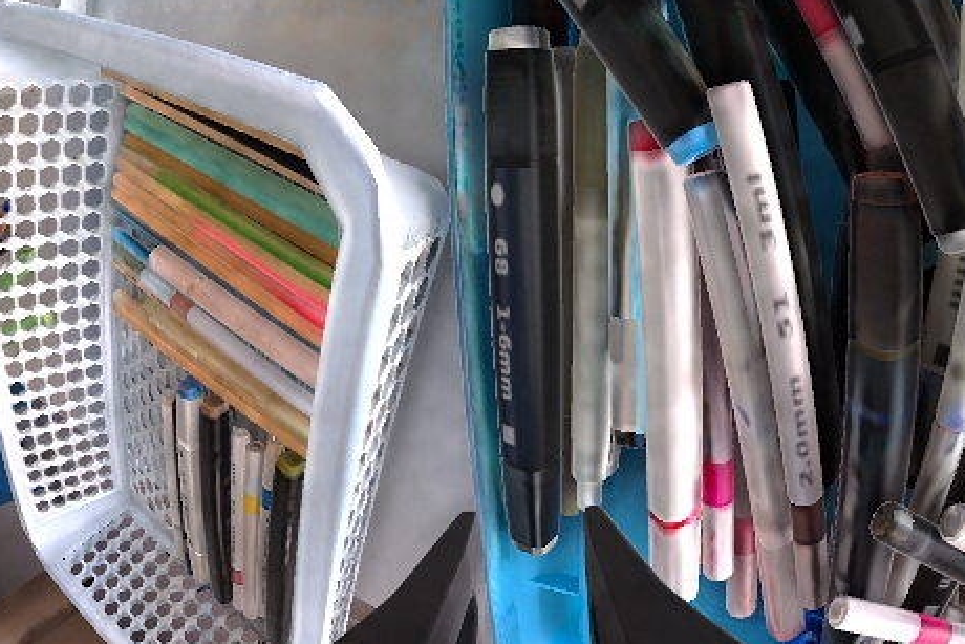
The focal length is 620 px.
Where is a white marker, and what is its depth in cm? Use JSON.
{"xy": [668, 317], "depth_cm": 13.6}
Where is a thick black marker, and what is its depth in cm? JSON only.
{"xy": [523, 187], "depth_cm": 14.2}
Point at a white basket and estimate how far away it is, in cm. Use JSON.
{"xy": [374, 280], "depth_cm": 11.2}
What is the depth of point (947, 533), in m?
0.12
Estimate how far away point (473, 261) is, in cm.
16.8
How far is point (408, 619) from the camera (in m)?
0.07
